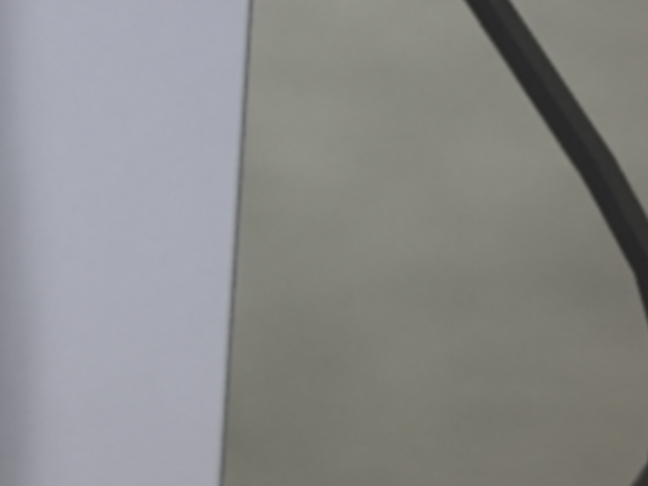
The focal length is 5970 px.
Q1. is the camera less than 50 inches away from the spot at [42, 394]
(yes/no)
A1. Yes.

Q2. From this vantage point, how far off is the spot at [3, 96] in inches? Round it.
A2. 21 inches.

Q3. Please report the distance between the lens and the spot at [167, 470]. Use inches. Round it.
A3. 20 inches.

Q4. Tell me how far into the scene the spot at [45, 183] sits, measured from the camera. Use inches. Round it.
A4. 21 inches.

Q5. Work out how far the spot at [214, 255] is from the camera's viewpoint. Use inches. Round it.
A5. 21 inches.

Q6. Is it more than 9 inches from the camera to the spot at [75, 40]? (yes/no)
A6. Yes.

